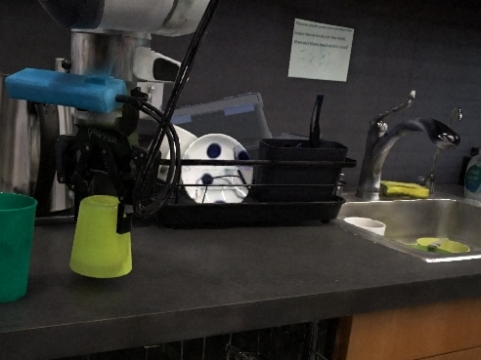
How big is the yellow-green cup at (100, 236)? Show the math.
Actual size: about 10.2 cm
Opposite edges: (100, 195), (100, 278)
Size in the image = 278 - 195 = 83 px
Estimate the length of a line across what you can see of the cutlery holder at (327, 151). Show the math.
Actual size: about 16.7 cm
Opposite edges: (258, 149), (347, 151)
Size in the image = sqrt((347 - 258)^2 + (151 - 149)^2) = 89 px
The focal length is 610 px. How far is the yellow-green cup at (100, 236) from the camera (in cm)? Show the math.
Distance from the camera = focal length * actual size / size in the image = 610 * 10.2 / 83 = 75.0 cm
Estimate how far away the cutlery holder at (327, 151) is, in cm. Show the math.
Distance from the camera = focal length * actual size / size in the image = 610 * 16.7 / 89 = 114.5 cm
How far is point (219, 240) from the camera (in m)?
1.000
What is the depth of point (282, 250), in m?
0.974
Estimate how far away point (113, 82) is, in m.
0.590
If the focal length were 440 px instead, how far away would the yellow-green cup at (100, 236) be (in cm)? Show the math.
Distance from the camera = focal length * actual size / size in the image = 440 * 10.2 / 83 = 54.1 cm
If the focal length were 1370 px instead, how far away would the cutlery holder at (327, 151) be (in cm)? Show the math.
Distance from the camera = focal length * actual size / size in the image = 1370 * 16.7 / 89 = 257.1 cm
